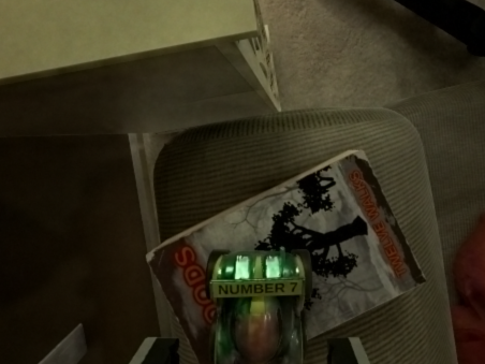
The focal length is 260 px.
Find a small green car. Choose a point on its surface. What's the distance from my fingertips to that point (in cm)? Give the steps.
Where the fingertips would meet: at (253, 348), depth ≈ 12.5 cm
Small green car: at (275, 336), depth ≈ 13.7 cm
Ahead = object depth − fingertip depth = 13.7 − 12.5 = 1.2 cm
Right of the fingertips ≈ 1.1 cm
Down from the fingertips ≈ 0.3 cm
Straight-line distance = √(ahead² + right² + down²) = √(1.2² + 1.1² + 0.3²) = 1.7 cm
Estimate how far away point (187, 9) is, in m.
0.141
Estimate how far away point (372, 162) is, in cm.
23.4
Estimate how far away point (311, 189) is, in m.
0.183
